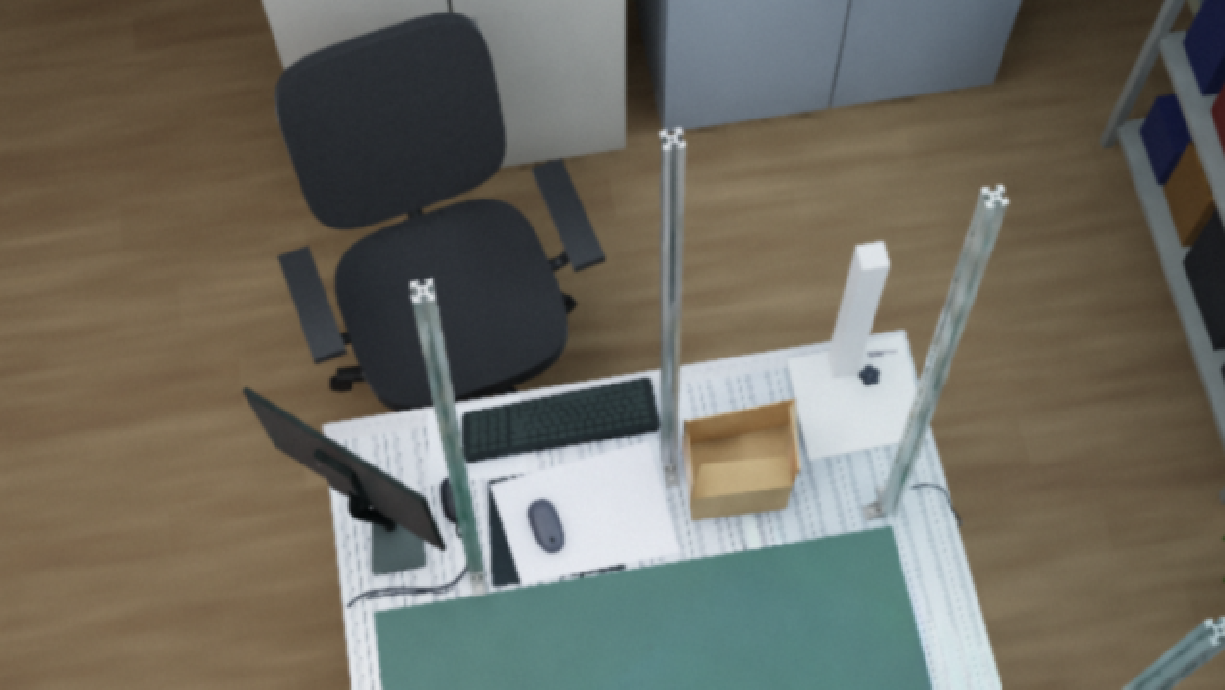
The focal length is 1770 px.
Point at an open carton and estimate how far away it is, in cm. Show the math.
Location: (763, 453)
Edge pixels: (684, 466), (798, 452)
Size in the image = sqrt((798 - 684)^2 + (466 - 452)^2) = 115 px
Real size ≈ 22.0 cm
Depth = focal length * real size / size in the image = 1770 * 22.0 / 115 = 338.6 cm
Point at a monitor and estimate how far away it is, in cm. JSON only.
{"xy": [391, 538], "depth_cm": 342.7}
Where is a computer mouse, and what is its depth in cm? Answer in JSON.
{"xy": [546, 534], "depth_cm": 341.1}
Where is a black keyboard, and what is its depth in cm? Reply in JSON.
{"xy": [538, 432], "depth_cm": 351.2}
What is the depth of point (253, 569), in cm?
418.3
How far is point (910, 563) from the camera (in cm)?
341.1
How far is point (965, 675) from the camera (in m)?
3.322
